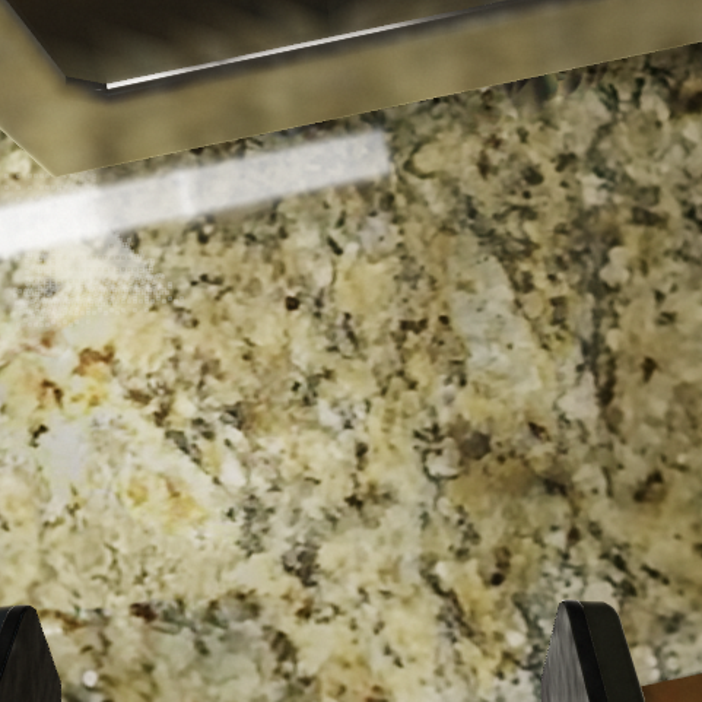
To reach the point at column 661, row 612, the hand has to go right.
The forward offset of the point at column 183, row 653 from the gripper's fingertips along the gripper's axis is 8.1 cm.
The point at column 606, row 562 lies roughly 17.2 cm from the fingertips.
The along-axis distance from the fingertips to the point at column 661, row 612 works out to 8.7 cm.
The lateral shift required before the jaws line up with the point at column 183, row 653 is 4.3 cm left.
